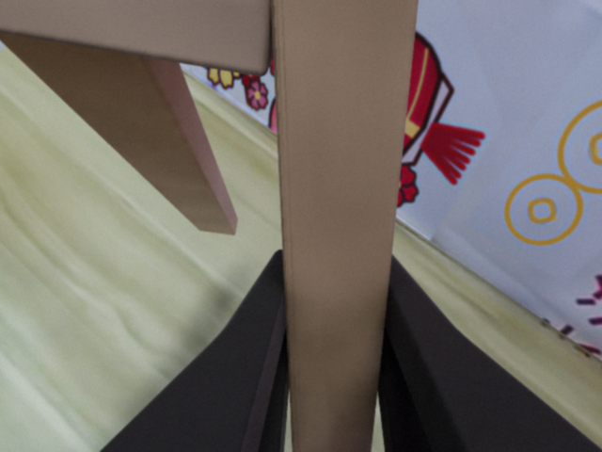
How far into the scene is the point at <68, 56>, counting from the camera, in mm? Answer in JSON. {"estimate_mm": 70}
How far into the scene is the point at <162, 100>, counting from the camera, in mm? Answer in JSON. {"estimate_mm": 82}
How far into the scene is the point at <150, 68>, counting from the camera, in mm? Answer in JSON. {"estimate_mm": 72}
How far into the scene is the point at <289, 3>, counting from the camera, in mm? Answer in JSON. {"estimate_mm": 54}
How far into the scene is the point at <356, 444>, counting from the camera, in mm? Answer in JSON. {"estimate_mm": 100}
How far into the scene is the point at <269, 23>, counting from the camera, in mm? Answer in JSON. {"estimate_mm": 57}
